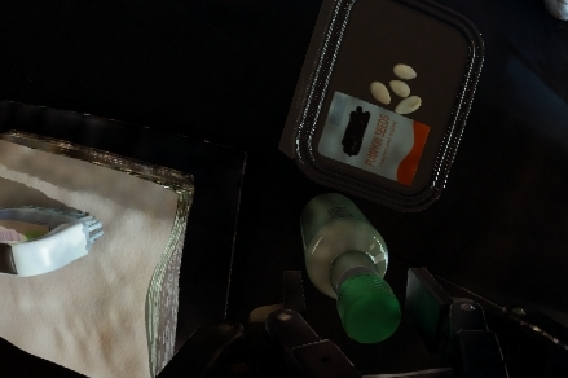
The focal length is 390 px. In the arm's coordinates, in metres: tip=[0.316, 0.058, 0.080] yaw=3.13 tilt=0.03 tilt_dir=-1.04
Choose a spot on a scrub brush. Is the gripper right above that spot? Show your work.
Scrub brush: at (7, 238)
Where the gripper would land: (347, 274)
Error right in the image ≈ -0.207 m
Error up in the image ≈ 0.010 m
Image right, in the arm's axes = (cos(yaw), sin(yaw)) = (cos(3.13), sin(3.13)) = (-1.000, 0.012)
Image up, in the arm's axes = (-sin(yaw), cos(yaw)) = (-0.012, -1.000)
Move = error right × image right + error up × image up = -0.207 × (-1.000, 0.012) + 0.010 × (-0.012, -1.000) = (0.207, -0.012) m
Target = tip + move = (0.316, 0.058) + (0.207, -0.012) = (0.523, 0.046) m
Length of the move = √(0.207² + (-0.012)²) = 0.207 m
Lined up (within 0.02 m)? 0.207 ≥ 0.02, so no
